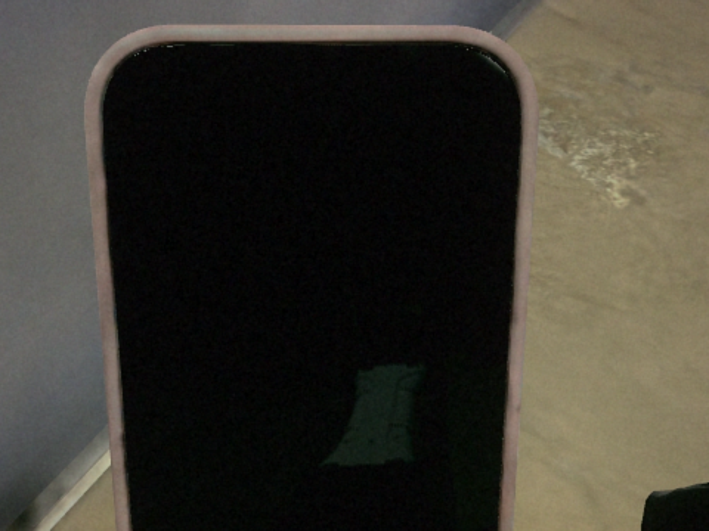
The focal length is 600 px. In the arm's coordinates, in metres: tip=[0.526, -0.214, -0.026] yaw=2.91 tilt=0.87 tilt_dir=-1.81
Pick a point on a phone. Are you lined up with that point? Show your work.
Phone: at (302, 325)
Where the gripper would land if lowered vertically: below the picture
Gap right in the picture ≈ 0.001 m
Gap up in the picture ≈ 0.031 m
Picture right, in the arm's axes = (cos(yaw), sin(yaw)) = (cos(2.91), sin(2.91)) = (-0.973, 0.230)
Picture up, in the arm's axes = (-sin(yaw), cos(yaw)) = (-0.230, -0.973)
Move = gap right * picture right + gap up * picture up = 0.001 * (-0.973, 0.230) + 0.031 * (-0.230, -0.973) = (-0.008, -0.030) m
Goal = tip + move = (0.526, -0.214) + (-0.008, -0.030) = (0.518, -0.244) m
Length of the move = sqrt((-0.008)^2 + (-0.030)^2) = 0.031 m
Lined up (within 0.02 m)? 0.031 >= 0.02, so no
